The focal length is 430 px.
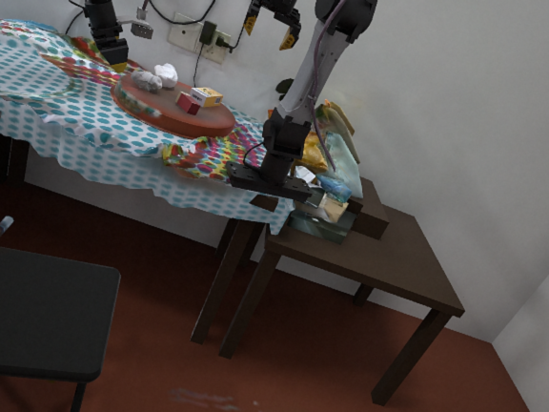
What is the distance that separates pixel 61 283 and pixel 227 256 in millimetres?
382

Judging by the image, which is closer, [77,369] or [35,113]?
[77,369]

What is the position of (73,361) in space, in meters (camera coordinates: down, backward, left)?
(0.235, -0.660, 0.303)

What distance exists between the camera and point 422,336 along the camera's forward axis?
1121mm

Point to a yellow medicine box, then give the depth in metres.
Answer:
(200,97), 1.135 metres

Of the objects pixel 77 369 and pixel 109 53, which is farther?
pixel 109 53

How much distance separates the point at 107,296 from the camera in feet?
2.608

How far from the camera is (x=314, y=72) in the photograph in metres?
0.829

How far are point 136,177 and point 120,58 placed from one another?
286 millimetres

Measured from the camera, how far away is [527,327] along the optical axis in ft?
5.322

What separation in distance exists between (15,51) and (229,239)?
0.819 meters

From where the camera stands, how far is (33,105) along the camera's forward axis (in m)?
0.869

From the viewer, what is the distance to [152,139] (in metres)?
0.944

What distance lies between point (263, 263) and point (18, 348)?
530mm

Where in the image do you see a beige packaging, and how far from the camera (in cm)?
(331, 210), 113.3 cm

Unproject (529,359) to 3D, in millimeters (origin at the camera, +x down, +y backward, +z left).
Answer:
(562, -1563, -937)

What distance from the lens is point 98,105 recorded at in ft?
3.261

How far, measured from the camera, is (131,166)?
0.861 m
